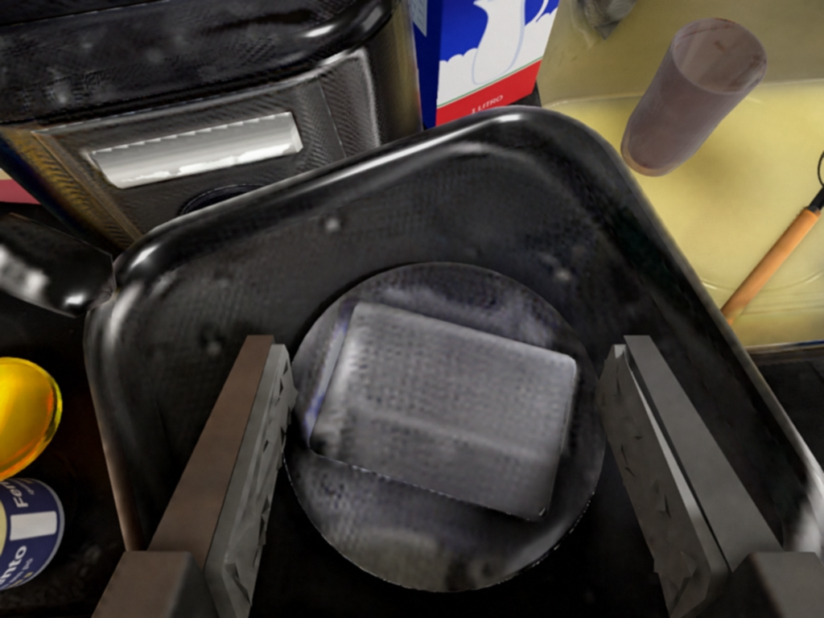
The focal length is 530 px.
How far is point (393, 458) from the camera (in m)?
0.09
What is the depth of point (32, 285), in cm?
9.3
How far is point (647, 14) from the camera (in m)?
0.45
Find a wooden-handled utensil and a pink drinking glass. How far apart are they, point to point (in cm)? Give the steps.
Wooden-handled utensil: pixel (772, 264), depth ≈ 46.5 cm
Pink drinking glass: pixel (726, 69), depth ≈ 42.8 cm
Offset in the image plane ≈ 16.7 cm
Depth offset = 46.5 - 42.8 = 3.7 cm
Straight-line distance = sqrt(offset in the image plane^2 + depth offset^2) = sqrt(16.7^2 + 3.7^2) = 17.1 cm
